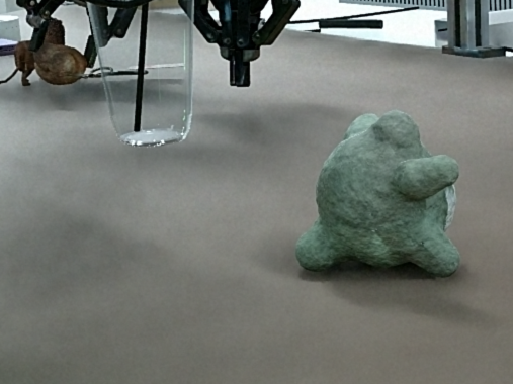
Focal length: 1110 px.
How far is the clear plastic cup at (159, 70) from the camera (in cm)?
96.4
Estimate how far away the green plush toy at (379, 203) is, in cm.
64.6
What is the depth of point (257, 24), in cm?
113.7
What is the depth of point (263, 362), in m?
0.526
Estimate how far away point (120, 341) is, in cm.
55.8
